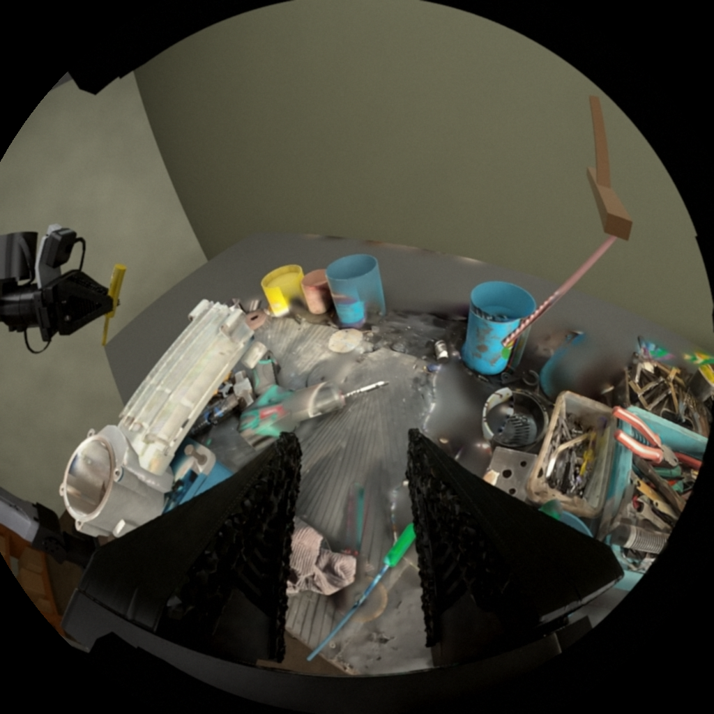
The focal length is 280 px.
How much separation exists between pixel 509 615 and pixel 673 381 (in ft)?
2.005

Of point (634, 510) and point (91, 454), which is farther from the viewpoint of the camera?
point (634, 510)

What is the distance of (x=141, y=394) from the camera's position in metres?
0.202

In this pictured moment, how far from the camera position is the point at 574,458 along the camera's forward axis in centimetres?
27.7

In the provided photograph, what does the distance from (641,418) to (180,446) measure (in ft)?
1.984

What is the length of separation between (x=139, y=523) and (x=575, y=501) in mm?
497

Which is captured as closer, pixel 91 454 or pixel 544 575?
pixel 544 575

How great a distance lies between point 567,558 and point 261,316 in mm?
705

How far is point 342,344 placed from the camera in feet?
1.818

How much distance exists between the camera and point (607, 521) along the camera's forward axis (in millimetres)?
184

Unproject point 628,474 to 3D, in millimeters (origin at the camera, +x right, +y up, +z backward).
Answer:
(389, -168, -240)

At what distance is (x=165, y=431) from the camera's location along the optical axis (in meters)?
0.207

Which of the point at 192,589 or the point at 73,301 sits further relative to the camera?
the point at 73,301

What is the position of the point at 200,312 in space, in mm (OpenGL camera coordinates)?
(-164, 46, -260)

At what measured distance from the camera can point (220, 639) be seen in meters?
0.028

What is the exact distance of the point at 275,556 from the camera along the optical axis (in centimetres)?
6.4

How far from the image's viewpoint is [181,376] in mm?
225
